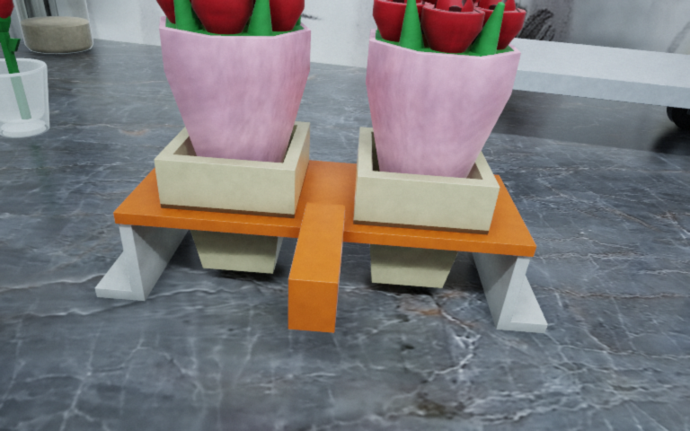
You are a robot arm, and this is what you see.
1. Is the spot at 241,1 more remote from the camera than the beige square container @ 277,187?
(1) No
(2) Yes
1
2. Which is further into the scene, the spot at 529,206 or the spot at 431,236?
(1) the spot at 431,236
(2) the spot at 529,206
2
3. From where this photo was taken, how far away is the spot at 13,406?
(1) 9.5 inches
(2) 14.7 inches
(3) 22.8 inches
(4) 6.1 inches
4
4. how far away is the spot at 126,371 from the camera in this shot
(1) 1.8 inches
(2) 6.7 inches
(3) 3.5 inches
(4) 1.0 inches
2
